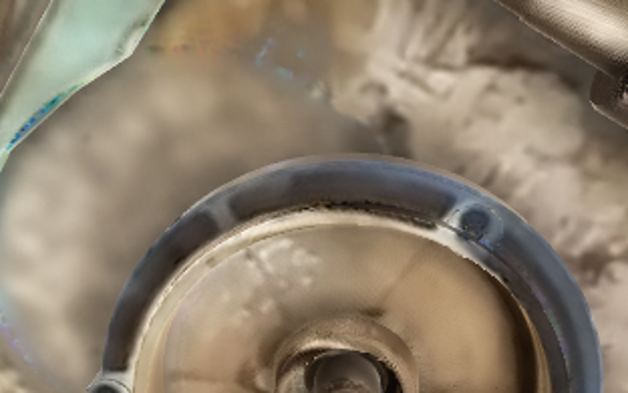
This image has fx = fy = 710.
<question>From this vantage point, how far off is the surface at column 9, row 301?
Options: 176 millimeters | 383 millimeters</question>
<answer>176 millimeters</answer>
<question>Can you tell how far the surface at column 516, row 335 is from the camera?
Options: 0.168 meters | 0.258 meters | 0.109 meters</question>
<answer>0.168 meters</answer>
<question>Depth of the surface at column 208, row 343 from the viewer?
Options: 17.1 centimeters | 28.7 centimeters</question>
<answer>17.1 centimeters</answer>
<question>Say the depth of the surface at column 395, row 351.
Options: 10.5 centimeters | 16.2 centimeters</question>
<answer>16.2 centimeters</answer>
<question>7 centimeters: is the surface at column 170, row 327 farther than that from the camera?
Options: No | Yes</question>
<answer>Yes</answer>
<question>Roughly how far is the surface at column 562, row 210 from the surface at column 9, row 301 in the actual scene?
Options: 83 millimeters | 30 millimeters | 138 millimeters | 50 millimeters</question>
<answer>138 millimeters</answer>
